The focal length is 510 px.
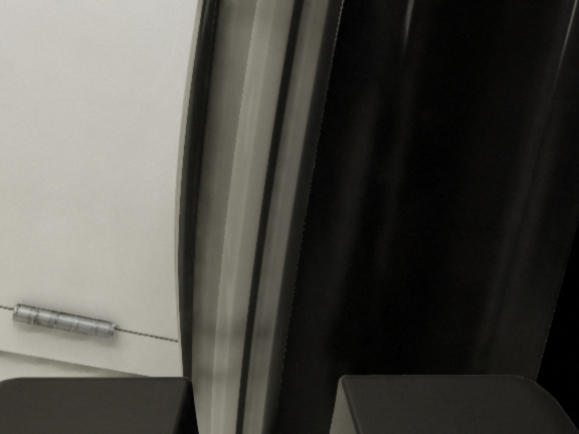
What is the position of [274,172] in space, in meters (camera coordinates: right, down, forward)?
(-0.004, -0.012, 0.137)

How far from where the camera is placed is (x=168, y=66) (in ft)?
2.472

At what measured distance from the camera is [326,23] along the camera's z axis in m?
0.109

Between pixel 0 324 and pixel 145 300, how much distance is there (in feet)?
0.584

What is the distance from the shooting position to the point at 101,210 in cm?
68.4

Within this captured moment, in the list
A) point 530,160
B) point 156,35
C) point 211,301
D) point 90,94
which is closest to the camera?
point 530,160

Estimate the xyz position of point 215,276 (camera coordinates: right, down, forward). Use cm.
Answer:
(-5.0, 4.0, 34.3)

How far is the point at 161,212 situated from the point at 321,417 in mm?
590

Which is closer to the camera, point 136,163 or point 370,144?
point 370,144

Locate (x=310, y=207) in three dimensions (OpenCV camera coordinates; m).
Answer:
(0.006, -0.003, 0.144)

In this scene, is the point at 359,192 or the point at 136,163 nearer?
the point at 359,192

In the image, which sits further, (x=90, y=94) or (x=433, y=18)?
(x=90, y=94)

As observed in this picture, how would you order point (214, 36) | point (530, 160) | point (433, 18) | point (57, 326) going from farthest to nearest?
point (57, 326)
point (214, 36)
point (433, 18)
point (530, 160)

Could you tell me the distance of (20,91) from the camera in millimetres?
672

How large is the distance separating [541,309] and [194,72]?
1.179ft

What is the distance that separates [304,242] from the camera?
14.6cm

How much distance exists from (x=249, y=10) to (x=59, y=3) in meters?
0.554

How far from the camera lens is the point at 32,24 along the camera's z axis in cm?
69.2

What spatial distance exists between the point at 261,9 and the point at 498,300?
11.8 centimetres

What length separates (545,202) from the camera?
0.360 feet

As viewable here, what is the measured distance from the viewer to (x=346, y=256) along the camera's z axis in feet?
0.489

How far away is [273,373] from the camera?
12.4cm

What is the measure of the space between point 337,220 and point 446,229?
3.0cm
